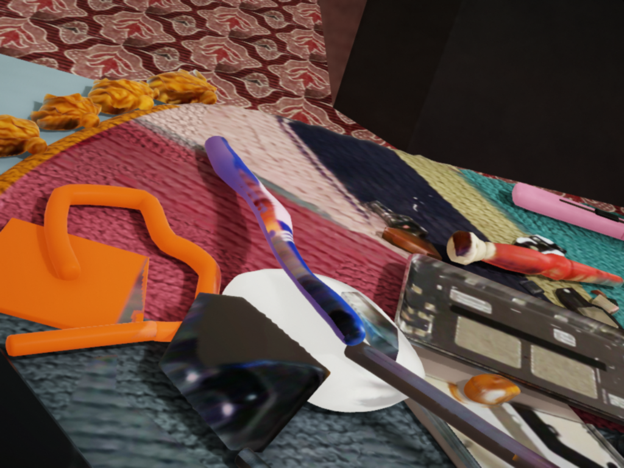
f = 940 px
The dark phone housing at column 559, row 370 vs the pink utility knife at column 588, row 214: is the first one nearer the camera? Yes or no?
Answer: Yes
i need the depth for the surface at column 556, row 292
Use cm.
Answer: ~45.6 cm
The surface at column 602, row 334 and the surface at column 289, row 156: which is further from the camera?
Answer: The surface at column 289, row 156
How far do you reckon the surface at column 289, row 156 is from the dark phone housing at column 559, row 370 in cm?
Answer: ~18.7 cm
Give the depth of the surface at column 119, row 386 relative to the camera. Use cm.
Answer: ~31.6 cm
